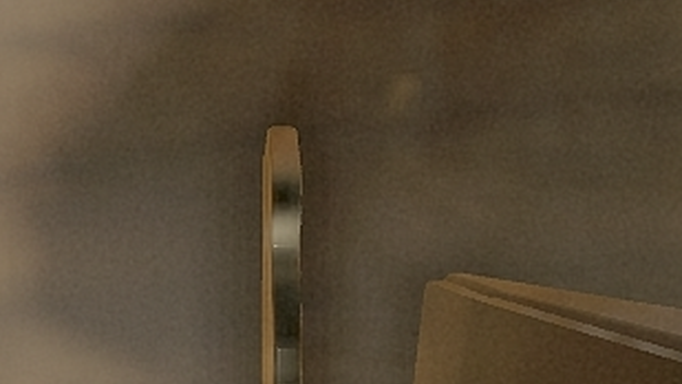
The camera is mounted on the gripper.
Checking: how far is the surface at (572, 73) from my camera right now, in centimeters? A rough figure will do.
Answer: 13 centimeters.
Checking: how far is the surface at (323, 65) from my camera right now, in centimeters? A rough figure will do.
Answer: 13 centimeters.
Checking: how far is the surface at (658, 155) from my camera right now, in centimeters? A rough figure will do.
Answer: 13 centimeters.
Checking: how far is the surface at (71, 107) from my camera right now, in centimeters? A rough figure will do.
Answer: 13 centimeters.
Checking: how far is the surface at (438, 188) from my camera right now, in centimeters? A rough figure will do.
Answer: 13 centimeters.
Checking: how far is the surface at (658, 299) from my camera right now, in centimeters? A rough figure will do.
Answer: 14 centimeters.
